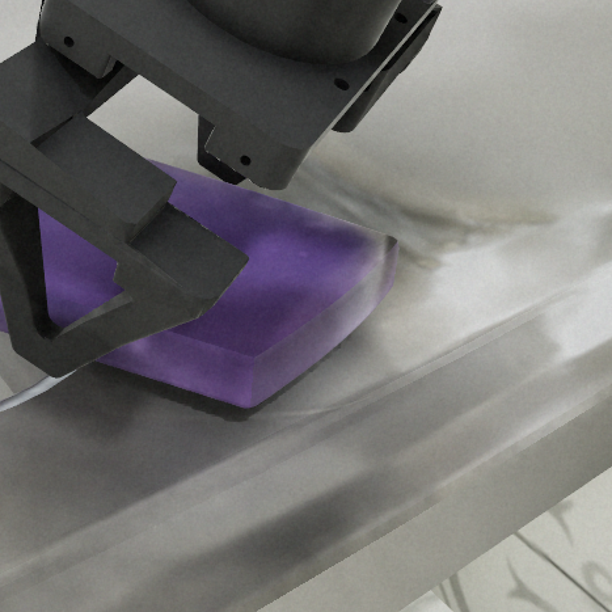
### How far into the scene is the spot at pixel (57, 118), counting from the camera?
26.6 cm

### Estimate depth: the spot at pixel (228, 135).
26.3 cm

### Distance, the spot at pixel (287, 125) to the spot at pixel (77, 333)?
7.9 cm

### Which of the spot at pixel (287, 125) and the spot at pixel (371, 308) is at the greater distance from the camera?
the spot at pixel (371, 308)

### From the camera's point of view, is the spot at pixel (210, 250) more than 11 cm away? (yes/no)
yes

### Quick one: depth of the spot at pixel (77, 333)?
30.6 cm

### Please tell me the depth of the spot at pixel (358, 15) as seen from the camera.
27.5 cm

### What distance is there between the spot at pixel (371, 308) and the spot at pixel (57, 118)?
13.1 cm

